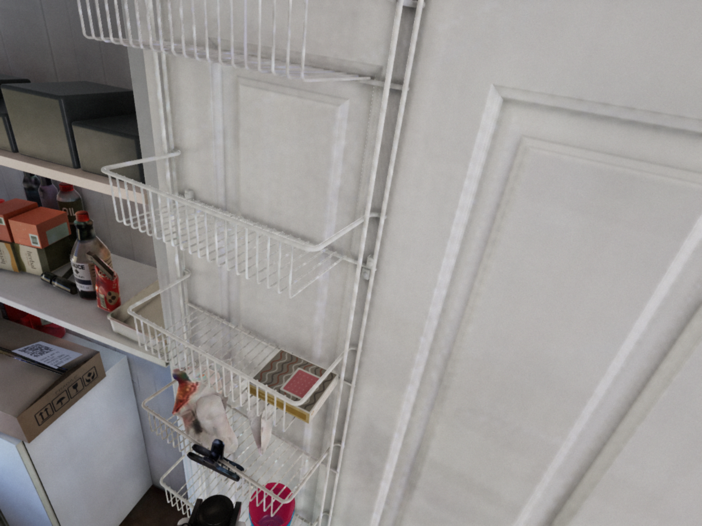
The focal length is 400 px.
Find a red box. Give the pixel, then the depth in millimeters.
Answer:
[6,232], 1037 millimeters

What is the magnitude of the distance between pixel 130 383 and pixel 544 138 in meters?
1.62

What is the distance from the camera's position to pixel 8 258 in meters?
1.07

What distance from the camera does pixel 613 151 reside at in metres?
0.32

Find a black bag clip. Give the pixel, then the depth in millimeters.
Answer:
[213,455], 560 millimeters

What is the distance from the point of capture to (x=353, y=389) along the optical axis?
0.55 m

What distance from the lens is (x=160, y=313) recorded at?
1003 millimetres

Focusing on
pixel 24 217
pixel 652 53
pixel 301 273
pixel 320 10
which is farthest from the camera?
pixel 24 217

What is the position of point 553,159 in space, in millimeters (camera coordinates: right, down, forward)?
(171, -87, 337)

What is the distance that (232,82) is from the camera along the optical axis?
1.540ft

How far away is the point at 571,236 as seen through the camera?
1.159ft

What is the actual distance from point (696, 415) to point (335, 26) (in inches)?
19.10

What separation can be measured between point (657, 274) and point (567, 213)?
0.284 feet

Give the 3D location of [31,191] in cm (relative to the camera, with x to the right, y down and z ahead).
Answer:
(-94.5, -21.2, 118.3)

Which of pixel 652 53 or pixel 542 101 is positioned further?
pixel 542 101

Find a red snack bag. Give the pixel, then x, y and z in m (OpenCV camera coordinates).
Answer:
[111,284], at (-0.554, 0.050, 0.923)

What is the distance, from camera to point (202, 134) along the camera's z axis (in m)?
0.51

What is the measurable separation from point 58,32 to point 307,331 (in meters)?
1.00

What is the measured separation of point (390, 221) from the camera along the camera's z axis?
43.0 centimetres

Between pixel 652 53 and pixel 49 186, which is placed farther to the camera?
pixel 49 186
